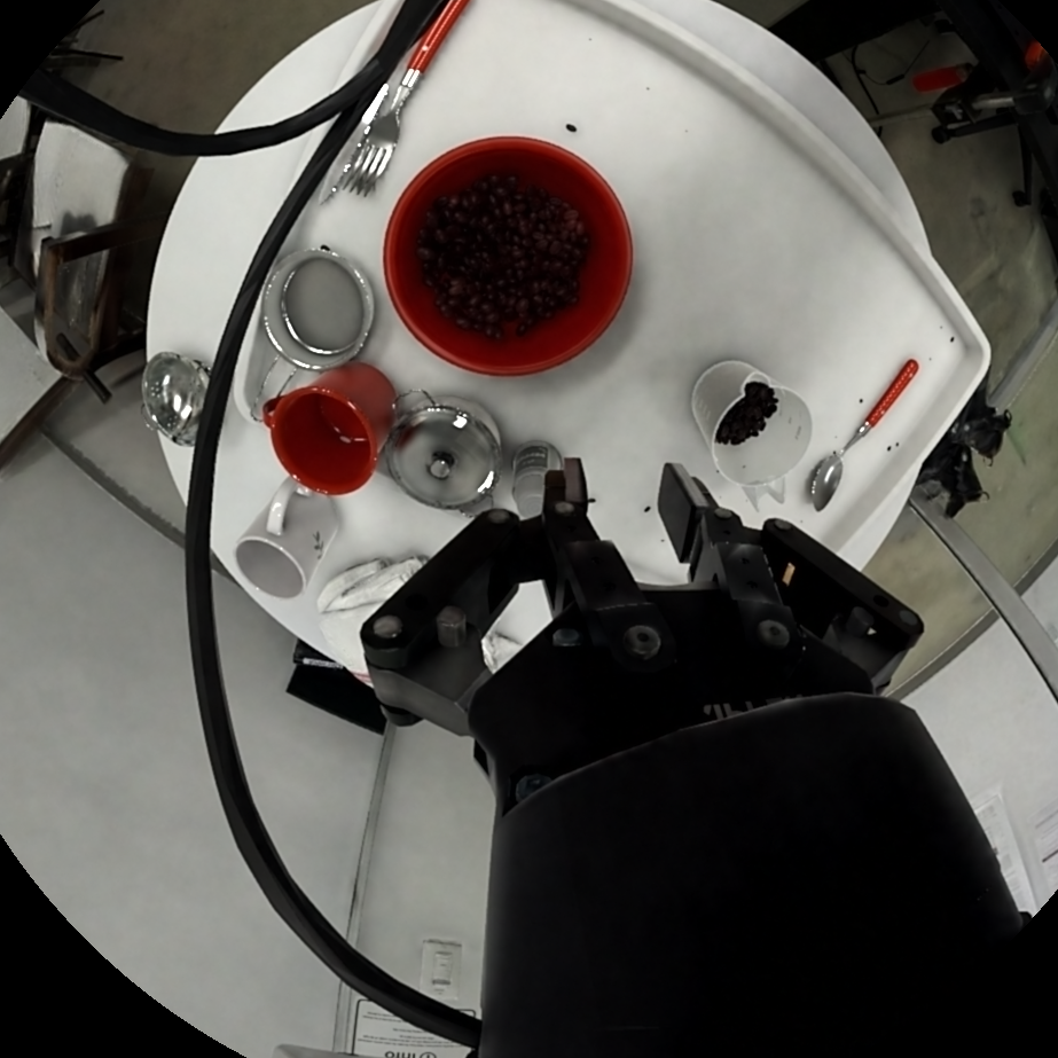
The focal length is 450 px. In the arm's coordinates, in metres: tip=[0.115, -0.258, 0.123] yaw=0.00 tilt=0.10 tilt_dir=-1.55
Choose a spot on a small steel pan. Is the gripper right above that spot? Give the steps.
Small steel pan: at (321, 336)
Where the gripper would land: (581, 343)
Gap right in the image ≈ -0.220 m
Gap up in the image ≈ 0.005 m
Image right, in the arm's axes = (cos(yaw), sin(yaw)) = (cos(0.00), sin(0.00)) = (1.000, 0.000)
Image up, in the arm's axes = (-sin(yaw), cos(yaw)) = (0.000, 1.000)
Move = gap right * image right + gap up * image up = -0.220 * (1.000, 0.000) + 0.005 * (0.000, 1.000) = (-0.220, 0.005) m
Goal = tip + move = (0.115, -0.258) + (-0.220, 0.005) = (-0.105, -0.253) m
Length of the move = sqrt((-0.220)^2 + 0.005^2) = 0.220 m
Lined up (within 0.02 m)? 0.220 >= 0.02, so no
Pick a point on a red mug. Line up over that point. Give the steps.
Red mug: at (335, 408)
Where the gripper would land: (581, 343)
Gap right in the image ≈ -0.215 m
Gap up in the image ≈ -0.063 m
Image right, in the arm's axes = (cos(yaw), sin(yaw)) = (cos(0.00), sin(0.00)) = (1.000, 0.000)
Image up, in the arm's axes = (-sin(yaw), cos(yaw)) = (0.000, 1.000)
Move = gap right * image right + gap up * image up = -0.215 * (1.000, 0.000) + (-0.063) * (0.000, 1.000) = (-0.215, -0.063) m
Goal = tip + move = (0.115, -0.258) + (-0.215, -0.063) = (-0.100, -0.321) m
Length of the move = sqrt((-0.215)^2 + (-0.063)^2) = 0.224 m
Lined up already (within 0.02 m)? 0.224 >= 0.02, so no
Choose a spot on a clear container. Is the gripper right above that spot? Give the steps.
Clear container: at (758, 461)
Where the gripper would land: (581, 343)
Gap right in the image ≈ 0.150 m
Gap up in the image ≈ -0.068 m
Image right, in the arm's axes = (cos(yaw), sin(yaw)) = (cos(0.00), sin(0.00)) = (1.000, 0.000)
Image up, in the arm's axes = (-sin(yaw), cos(yaw)) = (0.000, 1.000)
Move = gap right * image right + gap up * image up = 0.150 * (1.000, 0.000) + (-0.068) * (0.000, 1.000) = (0.150, -0.068) m
Goal = tip + move = (0.115, -0.258) + (0.150, -0.068) = (0.265, -0.326) m
Length of the move = sqrt(0.150^2 + (-0.068)^2) = 0.165 m
Lined up (within 0.02 m)? 0.165 >= 0.02, so no
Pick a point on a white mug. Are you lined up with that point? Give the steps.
White mug: at (305, 512)
Where the gripper would land: (581, 343)
Gap right in the image ≈ -0.252 m
Gap up in the image ≈ -0.156 m
Image right, in the arm's axes = (cos(yaw), sin(yaw)) = (cos(0.00), sin(0.00)) = (1.000, 0.000)
Image up, in the arm's axes = (-sin(yaw), cos(yaw)) = (0.000, 1.000)
Move = gap right * image right + gap up * image up = -0.252 * (1.000, 0.000) + (-0.156) * (0.000, 1.000) = (-0.252, -0.156) m
Goal = tip + move = (0.115, -0.258) + (-0.252, -0.156) = (-0.137, -0.414) m
Length of the move = sqrt((-0.252)^2 + (-0.156)^2) = 0.296 m
Lined up (within 0.02 m)? 0.296 >= 0.02, so no
